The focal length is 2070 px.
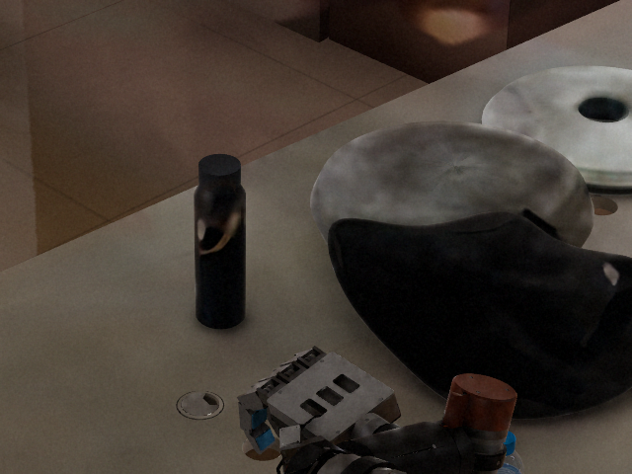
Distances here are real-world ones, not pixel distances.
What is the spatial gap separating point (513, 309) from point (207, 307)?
43.7cm

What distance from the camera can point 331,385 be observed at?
7.583 ft

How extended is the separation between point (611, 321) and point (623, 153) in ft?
1.807

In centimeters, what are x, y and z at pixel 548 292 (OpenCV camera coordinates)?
(31.5, 7.6, 280.4)

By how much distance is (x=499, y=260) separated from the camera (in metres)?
2.838

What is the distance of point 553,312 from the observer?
110.14 inches

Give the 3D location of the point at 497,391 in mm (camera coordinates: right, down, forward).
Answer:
(186, 158, 2121)

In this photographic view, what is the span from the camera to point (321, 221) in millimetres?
3019

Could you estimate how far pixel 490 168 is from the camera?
3051mm

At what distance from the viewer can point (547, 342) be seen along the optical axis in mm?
2748

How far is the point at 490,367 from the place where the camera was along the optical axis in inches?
108.63

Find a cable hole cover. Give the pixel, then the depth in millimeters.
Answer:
[200, 408], 2772 millimeters

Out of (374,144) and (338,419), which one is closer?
(338,419)

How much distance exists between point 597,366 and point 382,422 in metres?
0.599

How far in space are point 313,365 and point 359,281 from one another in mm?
497

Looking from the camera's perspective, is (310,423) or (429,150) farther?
(429,150)

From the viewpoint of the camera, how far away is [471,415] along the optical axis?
6.898 ft

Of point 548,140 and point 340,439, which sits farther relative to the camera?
point 548,140
